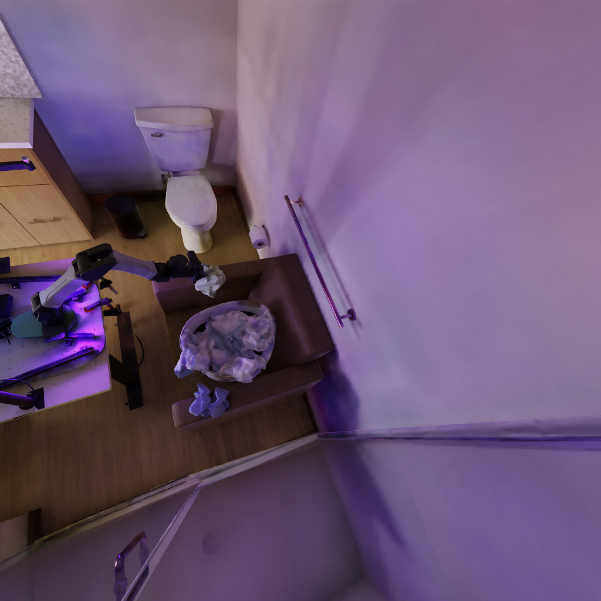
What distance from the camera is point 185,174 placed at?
217.0cm

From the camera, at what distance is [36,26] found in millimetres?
1363

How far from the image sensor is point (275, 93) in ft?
4.320

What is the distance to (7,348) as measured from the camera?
1064mm

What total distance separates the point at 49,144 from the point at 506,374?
2.617 metres

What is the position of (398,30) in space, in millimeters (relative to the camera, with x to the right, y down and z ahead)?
(226, -626, 625)

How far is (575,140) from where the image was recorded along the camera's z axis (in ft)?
1.295

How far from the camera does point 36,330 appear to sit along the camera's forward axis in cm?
108.8

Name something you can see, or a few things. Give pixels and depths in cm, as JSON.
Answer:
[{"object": "white laundry basket", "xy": [241, 304], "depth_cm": 136.5}, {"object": "black pedal bin", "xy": [134, 222], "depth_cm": 212.1}, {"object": "crumpled towel", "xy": [236, 360], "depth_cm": 118.4}, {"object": "long thin bar", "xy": [350, 312], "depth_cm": 107.4}]

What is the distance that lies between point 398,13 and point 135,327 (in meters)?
2.103

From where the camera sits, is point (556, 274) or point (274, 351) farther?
point (274, 351)

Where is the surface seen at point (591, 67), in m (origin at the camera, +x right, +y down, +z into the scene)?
(0.394, -0.316, 0.366)

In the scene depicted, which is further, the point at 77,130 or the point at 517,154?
the point at 77,130

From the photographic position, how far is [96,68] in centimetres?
157.4

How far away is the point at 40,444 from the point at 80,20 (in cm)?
229.0

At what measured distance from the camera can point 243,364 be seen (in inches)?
46.01

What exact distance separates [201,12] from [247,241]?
145.8 centimetres

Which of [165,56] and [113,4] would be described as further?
[165,56]
